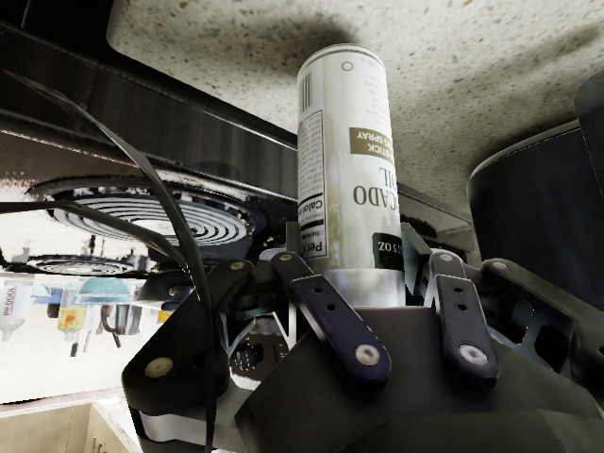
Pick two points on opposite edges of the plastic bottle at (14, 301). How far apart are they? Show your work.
Actual size ≈ 25.3 cm
Edges: (5, 341), (19, 280)
Size in pixels = √((19 - 5)² + (341 - 280)²) = 63 px
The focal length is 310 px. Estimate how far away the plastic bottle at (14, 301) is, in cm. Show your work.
Distance from the camera = focal length · actual size / size in pixels = 310 · 25.3 / 63 = 124.5 cm
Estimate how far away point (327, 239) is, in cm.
13.8
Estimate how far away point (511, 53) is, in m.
0.195
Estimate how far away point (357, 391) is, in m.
0.070
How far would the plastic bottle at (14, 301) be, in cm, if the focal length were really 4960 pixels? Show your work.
Distance from the camera = focal length · actual size / size in pixels = 4960 · 25.3 / 63 = 1991.9 cm
